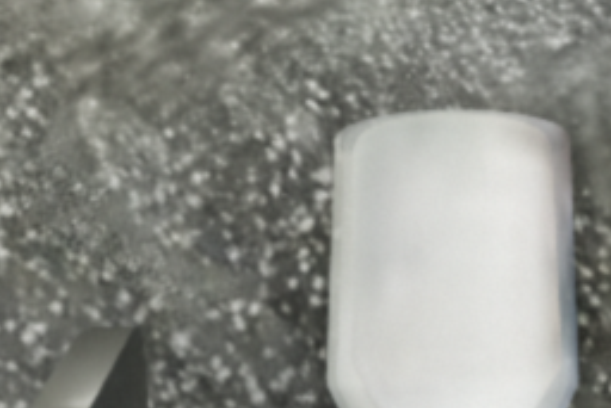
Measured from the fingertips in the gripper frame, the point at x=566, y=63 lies twenty-six millimetres to the right, sixteen millimetres up and eighty-four millimetres forward.
